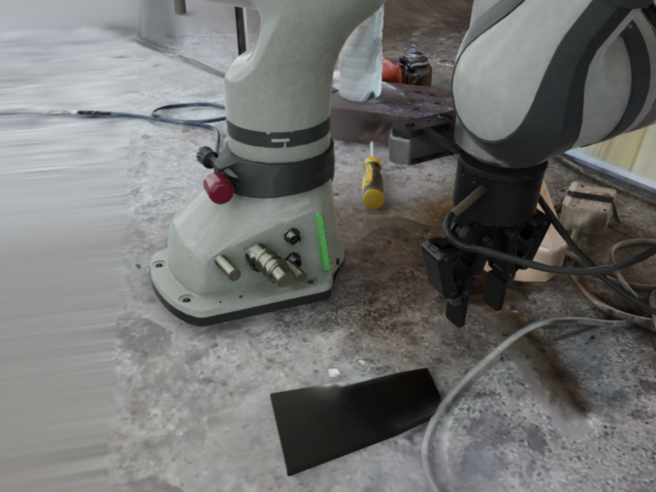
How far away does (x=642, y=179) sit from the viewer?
1.053m

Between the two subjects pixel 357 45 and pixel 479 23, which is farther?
pixel 357 45

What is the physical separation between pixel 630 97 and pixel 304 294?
42.5 cm

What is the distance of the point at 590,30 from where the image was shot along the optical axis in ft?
1.304

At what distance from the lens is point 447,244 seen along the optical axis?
2.130 feet

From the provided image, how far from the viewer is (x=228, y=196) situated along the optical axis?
745 millimetres

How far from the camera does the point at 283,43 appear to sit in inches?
26.70

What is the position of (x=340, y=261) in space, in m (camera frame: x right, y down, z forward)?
(0.014, 0.018, 0.848)

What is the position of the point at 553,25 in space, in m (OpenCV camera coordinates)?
(0.126, -0.123, 0.411)

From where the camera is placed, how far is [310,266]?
81.1 cm

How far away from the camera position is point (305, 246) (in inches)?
31.35

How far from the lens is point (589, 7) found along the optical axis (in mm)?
393

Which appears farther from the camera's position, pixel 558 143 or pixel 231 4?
pixel 231 4

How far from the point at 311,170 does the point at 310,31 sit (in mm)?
151

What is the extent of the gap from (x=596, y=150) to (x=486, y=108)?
28.66 inches

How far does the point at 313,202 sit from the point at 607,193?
1.406 ft

